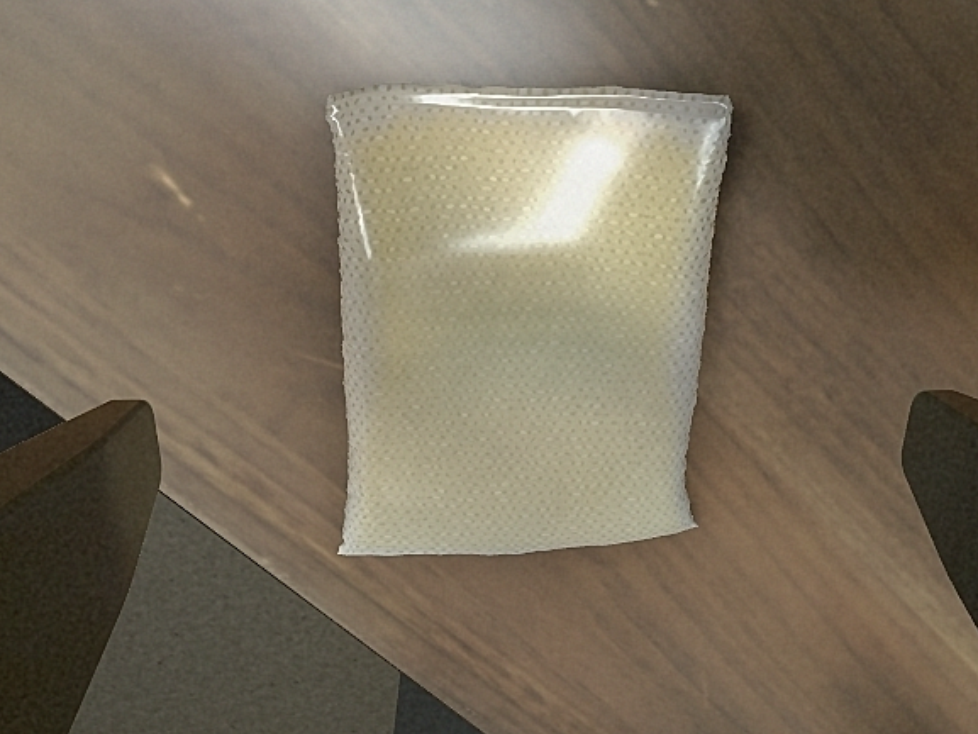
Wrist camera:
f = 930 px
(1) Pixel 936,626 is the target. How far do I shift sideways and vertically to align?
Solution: right: 11.2 cm / down: 11.5 cm
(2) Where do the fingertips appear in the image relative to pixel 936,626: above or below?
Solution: above
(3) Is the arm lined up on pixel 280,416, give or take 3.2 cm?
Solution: no
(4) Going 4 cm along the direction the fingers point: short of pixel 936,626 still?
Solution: yes
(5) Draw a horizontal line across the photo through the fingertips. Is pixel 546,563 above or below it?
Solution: below
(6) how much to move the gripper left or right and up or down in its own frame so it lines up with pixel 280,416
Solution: left: 5.2 cm / down: 5.1 cm
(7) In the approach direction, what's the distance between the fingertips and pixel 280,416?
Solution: 9.6 cm
